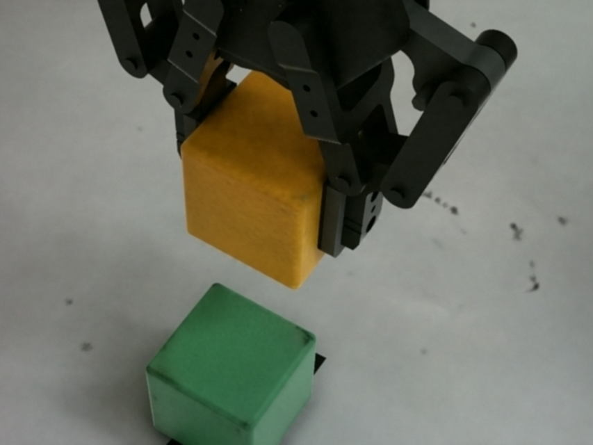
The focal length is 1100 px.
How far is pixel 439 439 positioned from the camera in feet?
1.444

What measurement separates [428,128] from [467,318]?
0.193m

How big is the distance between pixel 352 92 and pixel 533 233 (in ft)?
0.680

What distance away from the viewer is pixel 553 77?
57.0 cm

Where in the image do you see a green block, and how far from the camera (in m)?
(207,395), 0.395 m

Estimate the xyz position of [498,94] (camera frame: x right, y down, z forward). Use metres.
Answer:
(0.103, -0.065, 0.561)

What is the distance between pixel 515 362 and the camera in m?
0.464

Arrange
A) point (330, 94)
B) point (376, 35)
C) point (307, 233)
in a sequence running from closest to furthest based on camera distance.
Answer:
point (376, 35)
point (330, 94)
point (307, 233)

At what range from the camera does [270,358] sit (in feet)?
1.330

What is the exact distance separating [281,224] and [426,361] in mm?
139

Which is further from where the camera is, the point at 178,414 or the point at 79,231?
the point at 79,231

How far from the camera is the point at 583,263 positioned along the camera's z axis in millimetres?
497

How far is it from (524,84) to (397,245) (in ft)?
0.416

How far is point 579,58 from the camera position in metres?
0.580

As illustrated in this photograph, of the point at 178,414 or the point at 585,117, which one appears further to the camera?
the point at 585,117

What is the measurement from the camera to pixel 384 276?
1.604 feet

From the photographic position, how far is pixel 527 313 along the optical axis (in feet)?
1.572

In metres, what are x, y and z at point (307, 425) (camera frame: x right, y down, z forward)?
(0.004, 0.082, 0.442)
